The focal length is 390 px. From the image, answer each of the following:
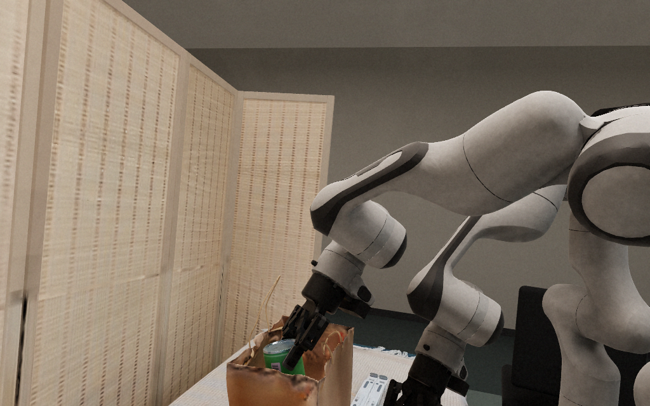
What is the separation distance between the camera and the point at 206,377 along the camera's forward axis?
113.2cm

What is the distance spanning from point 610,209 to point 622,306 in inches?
24.34

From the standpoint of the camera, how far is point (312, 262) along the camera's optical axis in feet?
2.462

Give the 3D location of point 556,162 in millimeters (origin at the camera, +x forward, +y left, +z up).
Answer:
(424, -251, 44)

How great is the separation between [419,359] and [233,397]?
364mm

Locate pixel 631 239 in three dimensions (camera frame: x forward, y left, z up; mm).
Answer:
(346, -271, -32)

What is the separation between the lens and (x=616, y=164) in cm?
33.3

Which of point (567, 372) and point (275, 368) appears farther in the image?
point (567, 372)

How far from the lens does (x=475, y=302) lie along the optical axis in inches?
28.03

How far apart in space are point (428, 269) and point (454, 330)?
118 mm

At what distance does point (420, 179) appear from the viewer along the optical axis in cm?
52.1

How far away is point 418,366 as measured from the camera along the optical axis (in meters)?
0.771

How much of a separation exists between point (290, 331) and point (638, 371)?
1440 millimetres

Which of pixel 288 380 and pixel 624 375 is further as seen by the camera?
pixel 624 375

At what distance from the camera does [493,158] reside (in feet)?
1.477

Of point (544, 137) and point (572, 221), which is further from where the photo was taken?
point (572, 221)

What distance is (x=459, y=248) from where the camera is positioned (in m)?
0.745
